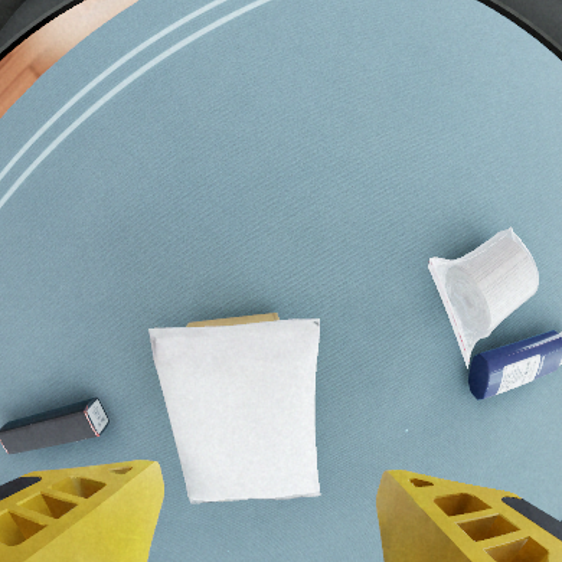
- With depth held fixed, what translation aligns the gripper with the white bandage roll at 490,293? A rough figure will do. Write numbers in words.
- right by ten centimetres, up by four centimetres
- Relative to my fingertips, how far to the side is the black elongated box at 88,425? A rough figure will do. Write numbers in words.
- left by ten centimetres
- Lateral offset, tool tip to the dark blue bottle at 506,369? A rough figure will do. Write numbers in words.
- right by thirteen centimetres
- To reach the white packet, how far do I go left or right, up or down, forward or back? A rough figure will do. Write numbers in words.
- left by two centimetres, up by one centimetre, forward by two centimetres
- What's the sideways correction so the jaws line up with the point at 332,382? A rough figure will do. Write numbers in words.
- right by three centimetres
